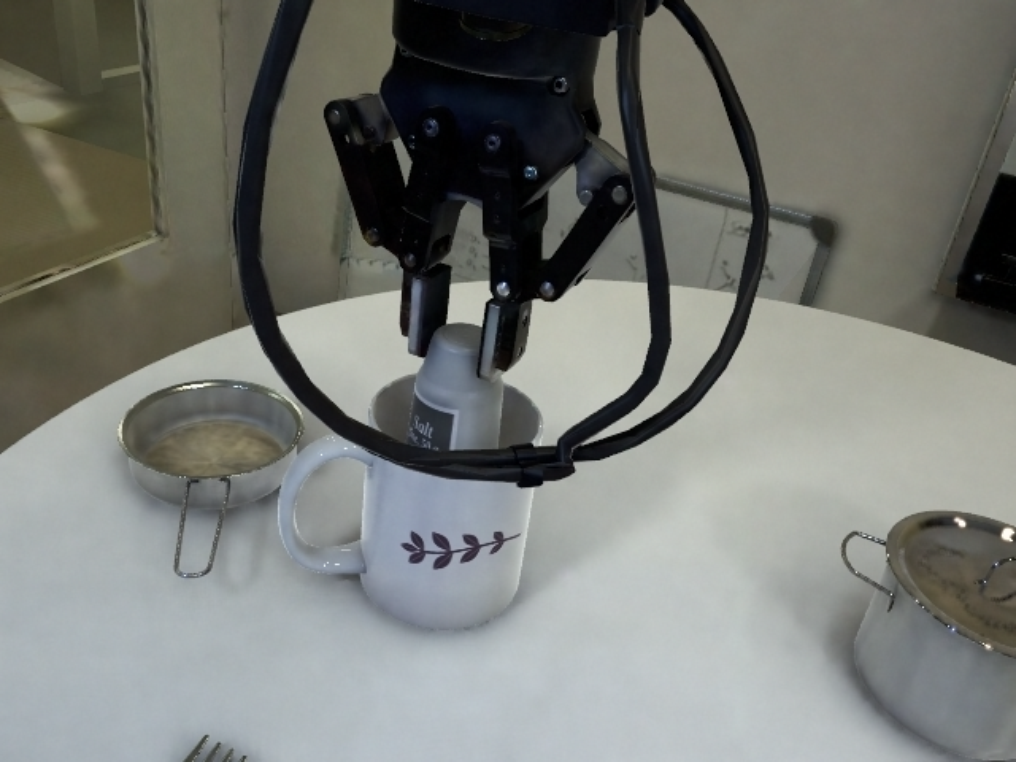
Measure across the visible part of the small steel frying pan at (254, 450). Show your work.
True size ≈ 8.8 cm
Opposite edges: (150, 496), (304, 428)
Size in pixels = sqrt((304 - 150)^2 + (496 - 428)^2) = 168 px
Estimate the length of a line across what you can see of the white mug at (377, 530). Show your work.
True size ≈ 11.9 cm
Opposite edges: (277, 503), (520, 569)
Size in pixels = sqrt((520 - 277)^2 + (569 - 503)^2) = 252 px
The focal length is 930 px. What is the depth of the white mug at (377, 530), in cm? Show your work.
Distance from the camera = focal length * true size / size in pixels = 930 * 11.9 / 252 = 43.9 cm
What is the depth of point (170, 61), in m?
1.641
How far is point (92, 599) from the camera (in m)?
0.435
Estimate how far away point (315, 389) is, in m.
0.210
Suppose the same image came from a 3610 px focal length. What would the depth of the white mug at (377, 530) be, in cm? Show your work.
Distance from the camera = focal length * true size / size in pixels = 3610 * 11.9 / 252 = 170.5 cm
